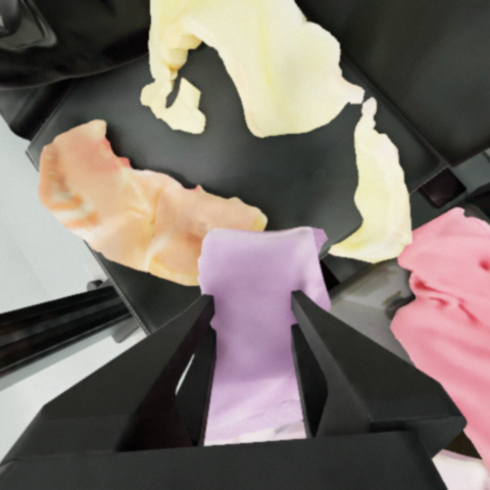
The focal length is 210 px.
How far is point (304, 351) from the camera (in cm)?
9.3
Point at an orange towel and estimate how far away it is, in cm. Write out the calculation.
Position in the image: (139, 211)
Endpoints: (112, 261), (162, 173)
Size in the image = √((162 − 112)² + (261 − 173)²) = 101 px
Physical size ≈ 14.9 cm
Depth = focal length × physical size ÷ size in the image = 210 × 14.9 ÷ 101 = 31.0 cm
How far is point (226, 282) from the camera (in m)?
0.091
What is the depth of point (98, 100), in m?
0.336
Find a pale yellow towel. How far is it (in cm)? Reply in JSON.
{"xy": [286, 47], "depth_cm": 23.0}
